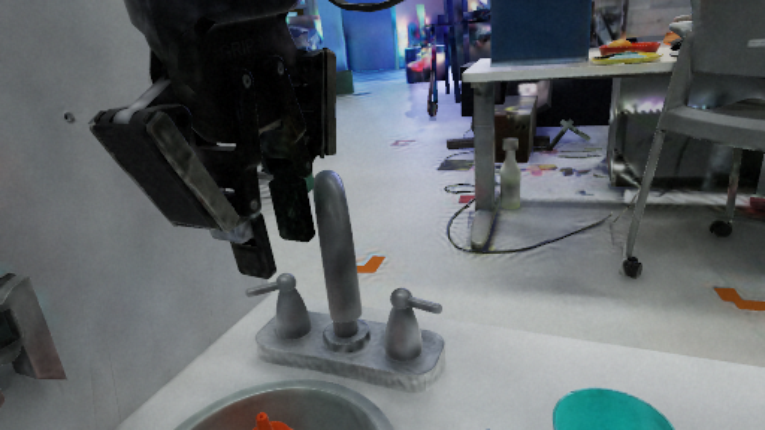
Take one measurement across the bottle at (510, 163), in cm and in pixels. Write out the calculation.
Actual size ≈ 28.1 cm
Edges: (510, 137), (510, 208)
Apparent size = 208 − 137 = 71 px
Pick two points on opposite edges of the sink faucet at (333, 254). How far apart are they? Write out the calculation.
Actual size ≈ 1.9 cm
Edges: (321, 256), (355, 251)
Apparent size = √((355 − 321)² + (256 − 251)²) = 34 px
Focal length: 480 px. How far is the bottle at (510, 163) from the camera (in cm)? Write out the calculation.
Distance = focal length × actual size / apparent size = 480 × 28.1 / 71 = 190.0 cm
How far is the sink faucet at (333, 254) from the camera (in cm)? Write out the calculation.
Distance = focal length × actual size / apparent size = 480 × 1.9 / 34 = 26.8 cm
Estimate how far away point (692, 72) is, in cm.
115.7
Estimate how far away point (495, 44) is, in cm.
140.3
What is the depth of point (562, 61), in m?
1.360
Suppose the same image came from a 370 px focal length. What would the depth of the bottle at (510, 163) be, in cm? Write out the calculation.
Distance = focal length × actual size / apparent size = 370 × 28.1 / 71 = 146.4 cm
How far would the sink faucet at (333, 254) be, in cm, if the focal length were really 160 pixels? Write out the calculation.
Distance = focal length × actual size / apparent size = 160 × 1.9 / 34 = 8.9 cm
